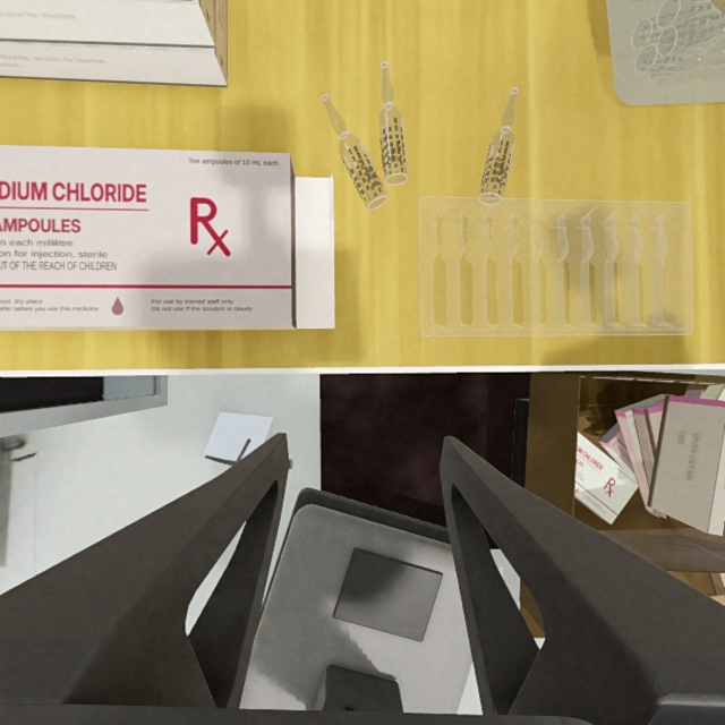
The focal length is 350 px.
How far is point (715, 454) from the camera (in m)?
0.560
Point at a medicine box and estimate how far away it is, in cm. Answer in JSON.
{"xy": [646, 414], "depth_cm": 66.1}
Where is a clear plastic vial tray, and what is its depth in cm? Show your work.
Pixel: (629, 266)
Opposite edges: (419, 266), (692, 266)
Size in the image = 692 - 419 = 273 px
Physical size: about 19.7 cm
Distance = focal length * physical size / size in the image = 350 * 19.7 / 273 = 25.3 cm
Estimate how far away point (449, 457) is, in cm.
10.4
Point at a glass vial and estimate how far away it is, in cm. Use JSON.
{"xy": [494, 175], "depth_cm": 24.1}
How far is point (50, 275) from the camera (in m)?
0.209
